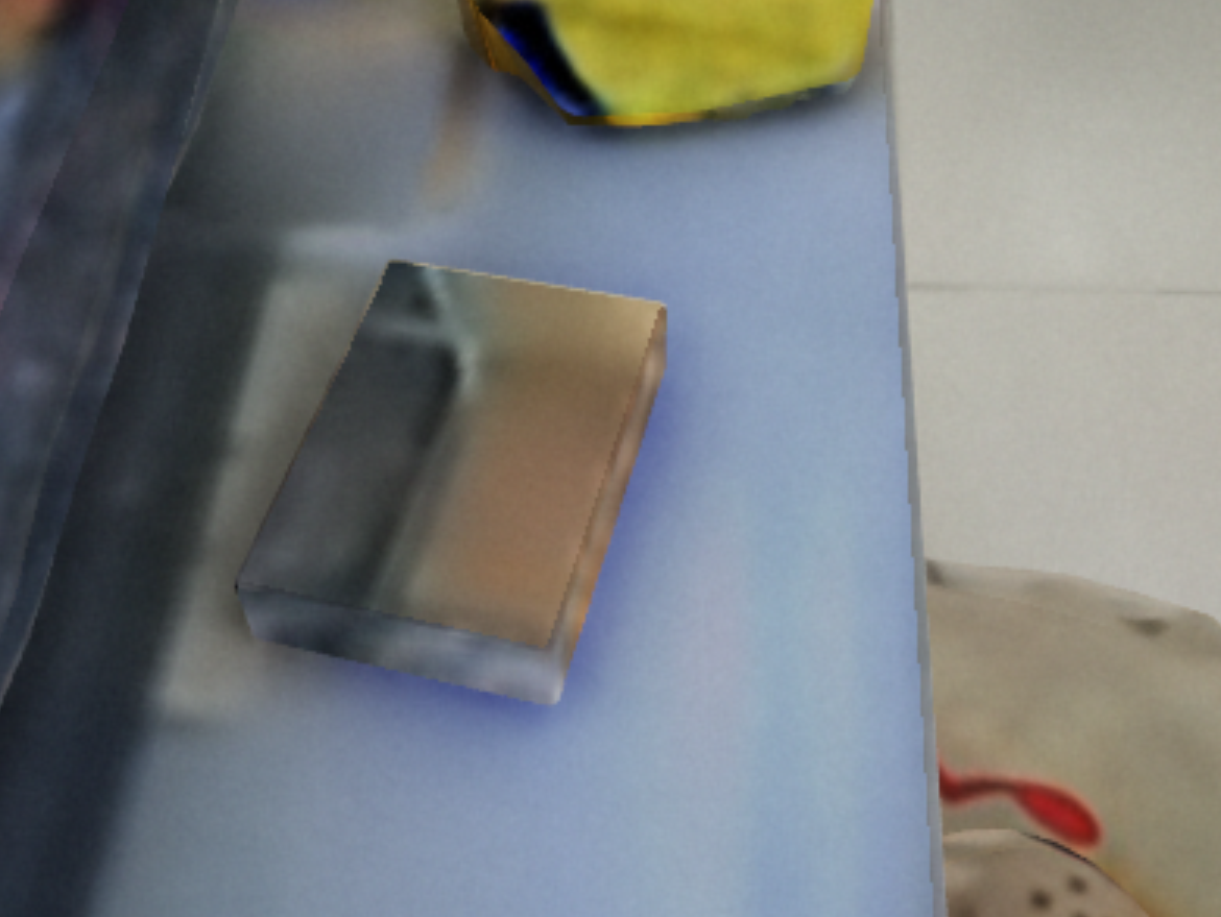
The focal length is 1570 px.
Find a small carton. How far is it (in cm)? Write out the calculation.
Pixel: (515, 439)
Edge pixels: (309, 422), (616, 521)
Apparent span = sqrt((616 - 309)^2 + (521 - 422)^2) = 323 px
True span ≈ 5.9 cm
Distance = focal length * true span / apparent span = 1570 * 5.9 / 323 = 28.7 cm
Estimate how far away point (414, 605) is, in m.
0.262
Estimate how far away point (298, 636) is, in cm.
27.6
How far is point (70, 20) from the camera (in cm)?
32.7
